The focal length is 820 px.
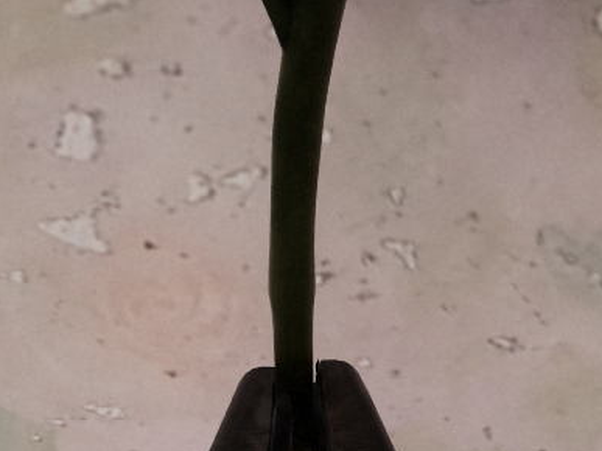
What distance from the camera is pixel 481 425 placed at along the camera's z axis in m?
0.22

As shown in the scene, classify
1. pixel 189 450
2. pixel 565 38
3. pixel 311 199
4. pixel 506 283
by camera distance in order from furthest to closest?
pixel 189 450 → pixel 506 283 → pixel 565 38 → pixel 311 199

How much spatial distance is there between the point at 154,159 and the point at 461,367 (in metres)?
0.09

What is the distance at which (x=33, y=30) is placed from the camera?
0.17 meters

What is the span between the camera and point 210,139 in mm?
181

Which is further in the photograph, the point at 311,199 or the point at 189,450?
the point at 189,450

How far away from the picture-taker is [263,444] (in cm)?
8.5

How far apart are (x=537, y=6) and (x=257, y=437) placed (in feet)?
0.38

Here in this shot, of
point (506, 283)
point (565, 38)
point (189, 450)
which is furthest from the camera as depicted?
point (189, 450)

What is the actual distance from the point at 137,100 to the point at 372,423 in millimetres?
111

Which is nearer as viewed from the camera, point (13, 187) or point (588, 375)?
point (13, 187)

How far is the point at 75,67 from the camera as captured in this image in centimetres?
17.4

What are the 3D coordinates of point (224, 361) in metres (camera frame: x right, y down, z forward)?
(-0.020, 0.035, 0.210)

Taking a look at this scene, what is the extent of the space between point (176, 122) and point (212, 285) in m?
0.04

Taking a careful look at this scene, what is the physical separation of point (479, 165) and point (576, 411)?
0.08 meters

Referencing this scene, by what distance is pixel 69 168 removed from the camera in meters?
0.18

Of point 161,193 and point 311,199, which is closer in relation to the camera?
point 311,199

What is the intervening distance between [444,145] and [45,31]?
87mm

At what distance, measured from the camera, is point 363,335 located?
205 millimetres

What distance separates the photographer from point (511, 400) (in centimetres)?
21.4

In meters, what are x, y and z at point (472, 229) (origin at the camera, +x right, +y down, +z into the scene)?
(0.040, 0.001, 0.190)

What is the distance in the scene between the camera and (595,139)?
17.9 centimetres

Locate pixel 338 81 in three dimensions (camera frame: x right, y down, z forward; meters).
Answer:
(0.008, -0.030, 0.174)
